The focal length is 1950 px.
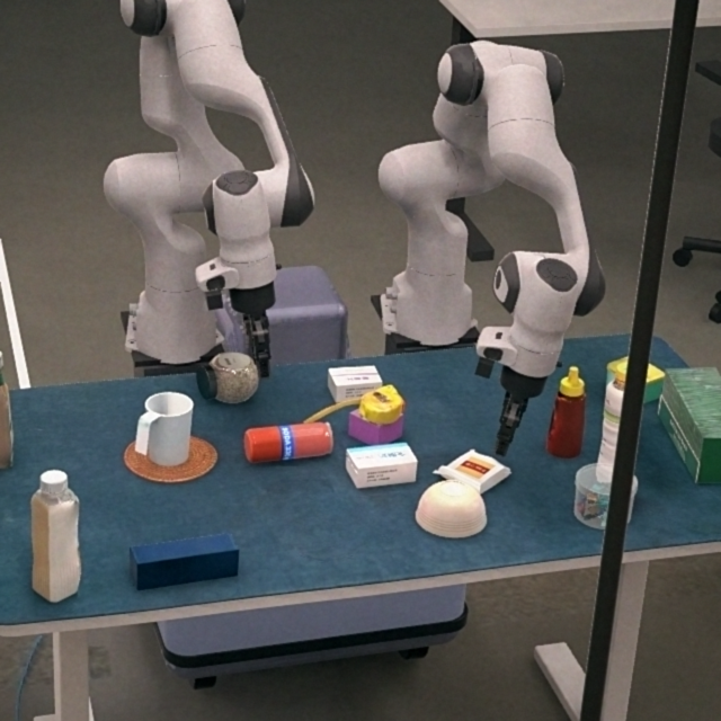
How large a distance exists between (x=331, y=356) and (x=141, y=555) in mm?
957

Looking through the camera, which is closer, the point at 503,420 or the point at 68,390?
the point at 503,420

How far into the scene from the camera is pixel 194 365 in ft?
11.854

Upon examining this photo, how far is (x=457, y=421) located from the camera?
347.6 centimetres

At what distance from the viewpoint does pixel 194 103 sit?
11.293ft

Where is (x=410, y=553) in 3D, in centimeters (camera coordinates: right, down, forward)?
(8.0, 30.8, 310.3)

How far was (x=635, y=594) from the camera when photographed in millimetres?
3618

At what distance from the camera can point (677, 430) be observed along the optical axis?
3426 millimetres

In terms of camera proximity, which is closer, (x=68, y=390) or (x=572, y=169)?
(x=572, y=169)

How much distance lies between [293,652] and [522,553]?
2.733 feet

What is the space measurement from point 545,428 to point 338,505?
46.2cm

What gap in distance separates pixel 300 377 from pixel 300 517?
18.42 inches

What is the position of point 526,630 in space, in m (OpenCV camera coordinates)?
(0.354, 0.575, 4.148)

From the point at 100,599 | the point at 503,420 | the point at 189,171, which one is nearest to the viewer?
the point at 100,599

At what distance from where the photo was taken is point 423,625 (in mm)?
3869

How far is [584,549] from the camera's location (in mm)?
3139

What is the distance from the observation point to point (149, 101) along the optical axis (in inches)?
135.27
